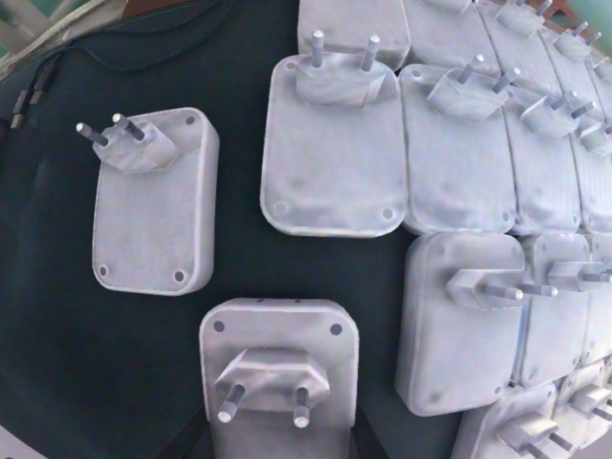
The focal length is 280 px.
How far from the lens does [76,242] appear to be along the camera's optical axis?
12.7cm

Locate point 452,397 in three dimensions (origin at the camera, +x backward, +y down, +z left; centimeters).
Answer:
(-9.9, 7.6, -6.6)

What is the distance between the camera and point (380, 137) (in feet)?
0.363

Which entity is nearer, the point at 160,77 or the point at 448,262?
the point at 448,262

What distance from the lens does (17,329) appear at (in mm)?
120

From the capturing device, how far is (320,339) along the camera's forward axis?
94 millimetres

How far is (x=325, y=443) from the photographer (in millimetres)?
88

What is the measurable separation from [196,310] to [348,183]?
0.091m

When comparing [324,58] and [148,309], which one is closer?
[324,58]

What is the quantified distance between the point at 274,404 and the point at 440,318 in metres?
0.074

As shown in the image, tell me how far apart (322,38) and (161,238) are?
0.321 feet

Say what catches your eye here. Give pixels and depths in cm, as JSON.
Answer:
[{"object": "white adapter", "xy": [257, 418], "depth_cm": 9.0}]

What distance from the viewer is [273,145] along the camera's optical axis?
0.110 m

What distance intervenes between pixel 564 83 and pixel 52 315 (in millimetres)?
378

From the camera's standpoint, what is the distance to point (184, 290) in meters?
0.105

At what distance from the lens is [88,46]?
0.143 meters

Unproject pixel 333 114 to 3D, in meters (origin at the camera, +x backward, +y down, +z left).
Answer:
(-0.112, -0.049, -0.012)

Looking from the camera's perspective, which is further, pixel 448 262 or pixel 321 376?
pixel 448 262
